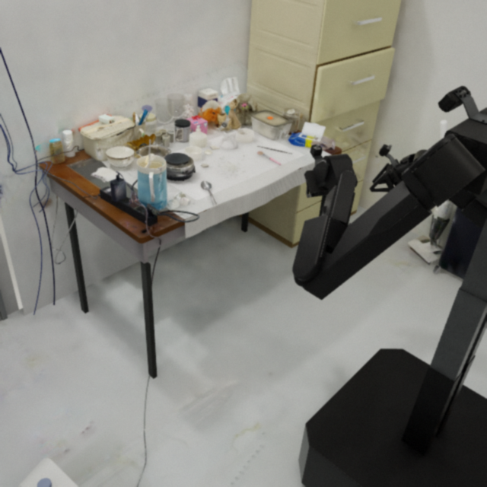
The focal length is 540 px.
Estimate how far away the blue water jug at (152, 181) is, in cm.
184.3
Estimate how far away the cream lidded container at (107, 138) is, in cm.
225.3
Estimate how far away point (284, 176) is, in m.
2.21
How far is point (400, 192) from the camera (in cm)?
116.0
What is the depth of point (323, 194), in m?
1.50
